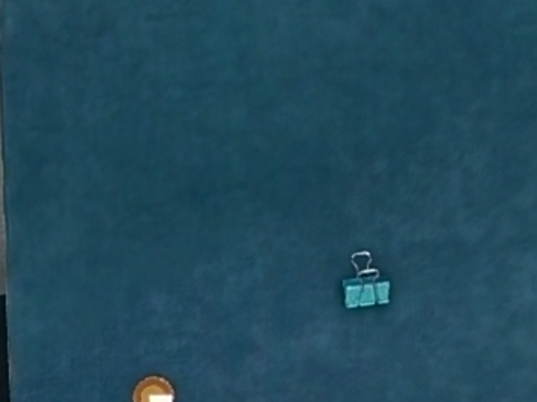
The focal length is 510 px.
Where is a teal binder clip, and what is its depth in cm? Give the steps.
Pixel: (366, 289)
Endpoints: (343, 281), (385, 276)
Span in pixels = √((385 − 343)² + (281 − 276)²) = 42 px
Actual span ≈ 3.1 cm
Distance = focal length × actual span ÷ span in pixels = 510 × 3.1 ÷ 42 = 37.6 cm
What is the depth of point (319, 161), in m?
0.38
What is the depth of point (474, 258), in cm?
38.6
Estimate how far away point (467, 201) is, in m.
0.39
